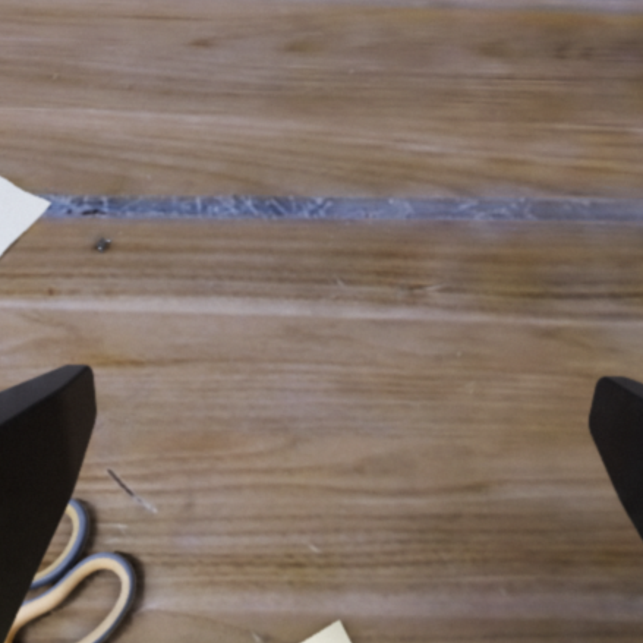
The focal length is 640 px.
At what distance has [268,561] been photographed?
0.346 metres

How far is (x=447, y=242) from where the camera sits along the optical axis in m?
0.452

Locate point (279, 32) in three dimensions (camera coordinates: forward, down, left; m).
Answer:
(0.546, -0.250, 0.037)

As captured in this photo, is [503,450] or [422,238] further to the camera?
[422,238]

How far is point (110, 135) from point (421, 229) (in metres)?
0.246

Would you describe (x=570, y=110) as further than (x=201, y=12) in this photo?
No

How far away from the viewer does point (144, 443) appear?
37.2cm

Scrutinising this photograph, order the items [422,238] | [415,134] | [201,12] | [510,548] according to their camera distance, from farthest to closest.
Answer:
[201,12], [415,134], [422,238], [510,548]

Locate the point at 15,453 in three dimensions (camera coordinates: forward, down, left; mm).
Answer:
(81, 17, 39)

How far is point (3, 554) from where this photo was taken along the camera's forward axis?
0.080 m

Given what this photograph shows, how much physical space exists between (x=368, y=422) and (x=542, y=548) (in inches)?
4.59

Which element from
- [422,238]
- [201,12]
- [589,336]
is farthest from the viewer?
[201,12]

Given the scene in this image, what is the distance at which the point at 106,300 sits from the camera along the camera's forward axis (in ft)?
1.359

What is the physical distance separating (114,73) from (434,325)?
0.331 m

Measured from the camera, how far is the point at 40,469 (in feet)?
0.288

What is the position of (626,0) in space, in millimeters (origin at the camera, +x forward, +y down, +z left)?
(591, -296, -281)

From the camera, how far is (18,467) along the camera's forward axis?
82mm

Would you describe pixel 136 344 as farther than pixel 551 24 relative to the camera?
No

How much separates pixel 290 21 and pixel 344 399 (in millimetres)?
353

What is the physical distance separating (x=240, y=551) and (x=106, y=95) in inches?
14.32

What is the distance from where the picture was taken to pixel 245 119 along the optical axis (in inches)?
19.54

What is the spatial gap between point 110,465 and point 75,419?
287 mm

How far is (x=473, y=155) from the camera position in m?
0.491
